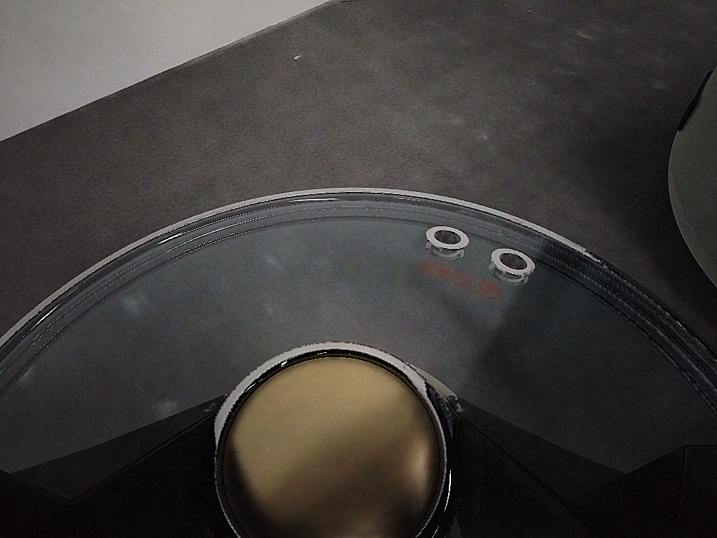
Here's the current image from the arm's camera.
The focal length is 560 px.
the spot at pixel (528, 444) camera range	84 millimeters.
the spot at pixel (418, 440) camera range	93 millimeters.
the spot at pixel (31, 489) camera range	56 millimeters.
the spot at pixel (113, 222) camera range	352 millimeters.
